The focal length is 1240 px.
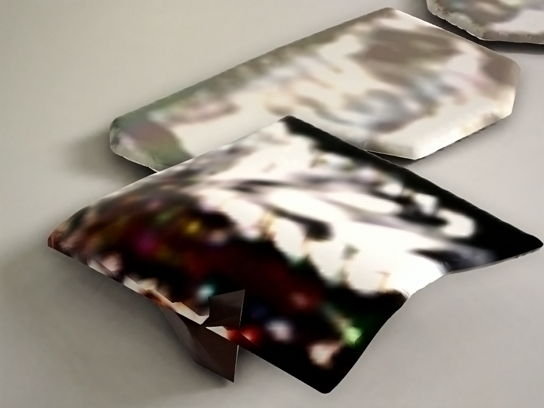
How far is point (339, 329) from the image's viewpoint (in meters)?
0.29

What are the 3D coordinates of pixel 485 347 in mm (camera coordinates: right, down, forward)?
(57, 38, 329)

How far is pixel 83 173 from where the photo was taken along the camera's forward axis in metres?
0.38

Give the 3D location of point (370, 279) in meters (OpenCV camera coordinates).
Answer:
(0.024, 0.018, 0.297)

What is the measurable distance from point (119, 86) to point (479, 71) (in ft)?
0.40

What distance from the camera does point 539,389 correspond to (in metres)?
0.32

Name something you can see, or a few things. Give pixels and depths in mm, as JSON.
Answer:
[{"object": "black white small package", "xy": [315, 239], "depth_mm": 314}]

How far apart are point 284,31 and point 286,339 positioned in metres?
0.19

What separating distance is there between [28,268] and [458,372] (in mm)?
123

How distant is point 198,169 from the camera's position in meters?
0.36

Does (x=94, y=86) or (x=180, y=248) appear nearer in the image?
(x=180, y=248)

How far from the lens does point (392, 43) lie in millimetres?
427

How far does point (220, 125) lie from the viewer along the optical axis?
1.281ft

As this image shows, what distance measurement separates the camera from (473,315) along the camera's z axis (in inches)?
13.32

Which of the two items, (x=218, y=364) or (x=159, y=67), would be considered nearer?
(x=218, y=364)

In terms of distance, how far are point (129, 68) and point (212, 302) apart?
0.15 m

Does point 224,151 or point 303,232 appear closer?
point 303,232

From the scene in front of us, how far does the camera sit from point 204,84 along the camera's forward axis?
0.41m
